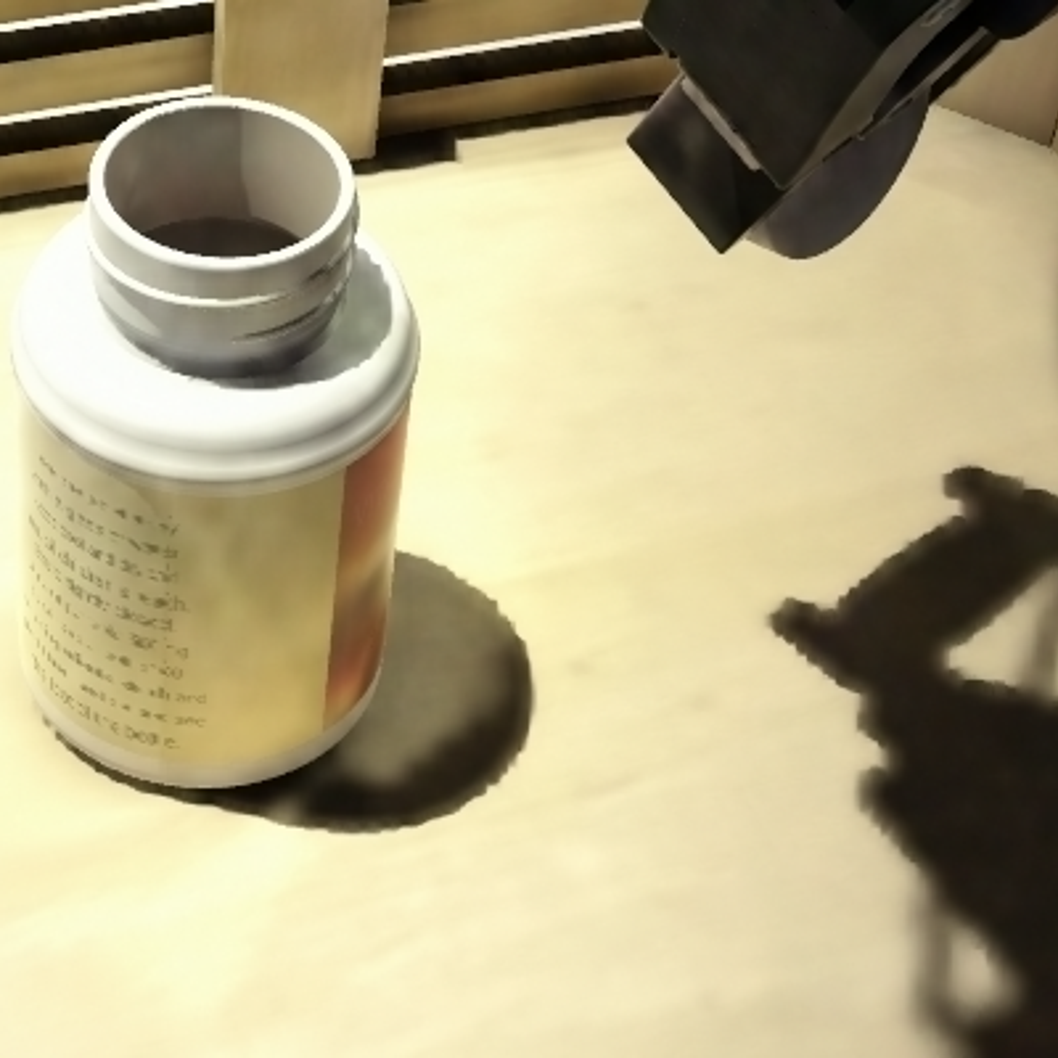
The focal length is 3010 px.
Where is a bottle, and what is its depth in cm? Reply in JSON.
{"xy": [189, 498], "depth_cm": 39.7}
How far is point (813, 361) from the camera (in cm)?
51.5
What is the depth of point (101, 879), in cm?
43.1
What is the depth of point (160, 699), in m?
0.43
